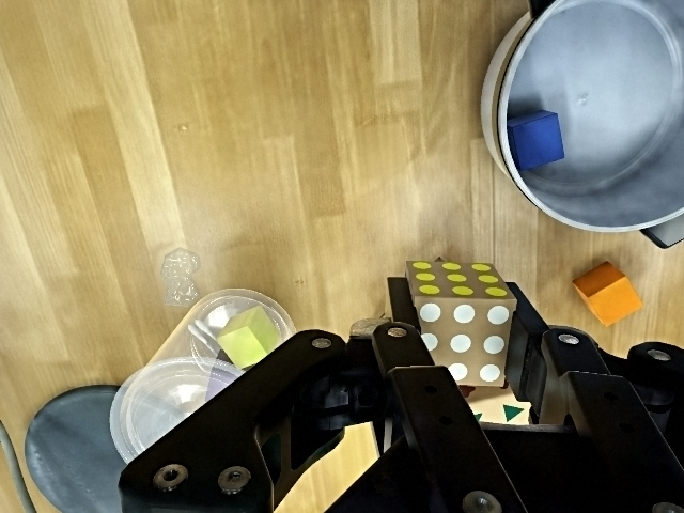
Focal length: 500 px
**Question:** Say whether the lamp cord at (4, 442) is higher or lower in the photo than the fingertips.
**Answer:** Lower.

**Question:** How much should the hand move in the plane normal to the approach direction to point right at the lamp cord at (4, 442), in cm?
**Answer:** Left by 28.5 cm / down by 17.6 cm.

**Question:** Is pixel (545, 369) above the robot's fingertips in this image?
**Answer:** No.

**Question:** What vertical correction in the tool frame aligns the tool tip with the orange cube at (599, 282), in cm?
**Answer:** Down by 4.9 cm.

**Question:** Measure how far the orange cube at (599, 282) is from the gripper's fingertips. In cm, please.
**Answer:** 18.9 cm.

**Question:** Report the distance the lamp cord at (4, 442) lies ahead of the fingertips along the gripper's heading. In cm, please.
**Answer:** 12.6 cm.

